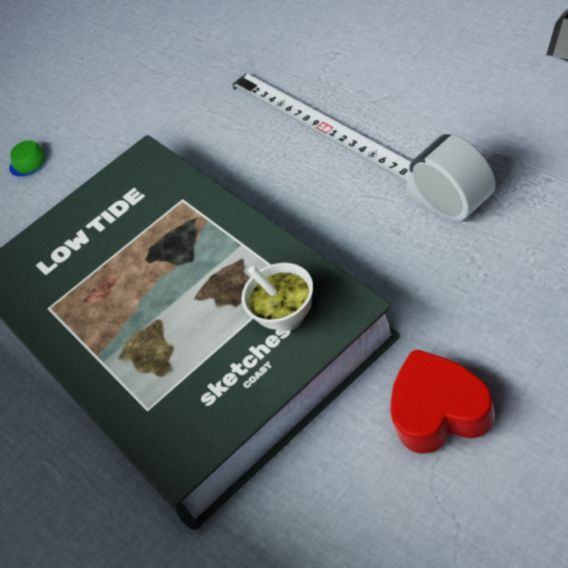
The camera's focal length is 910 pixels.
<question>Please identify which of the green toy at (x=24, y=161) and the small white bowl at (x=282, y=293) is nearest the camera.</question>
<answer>the small white bowl</answer>
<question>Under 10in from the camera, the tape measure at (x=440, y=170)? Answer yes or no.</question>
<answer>no</answer>
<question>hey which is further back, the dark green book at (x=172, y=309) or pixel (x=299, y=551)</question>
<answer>the dark green book at (x=172, y=309)</answer>
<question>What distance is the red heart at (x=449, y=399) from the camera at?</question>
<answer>approximately 18.8in</answer>
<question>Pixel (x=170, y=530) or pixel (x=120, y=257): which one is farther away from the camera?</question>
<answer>pixel (x=120, y=257)</answer>
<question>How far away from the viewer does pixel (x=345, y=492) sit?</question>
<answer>approximately 19.0in</answer>
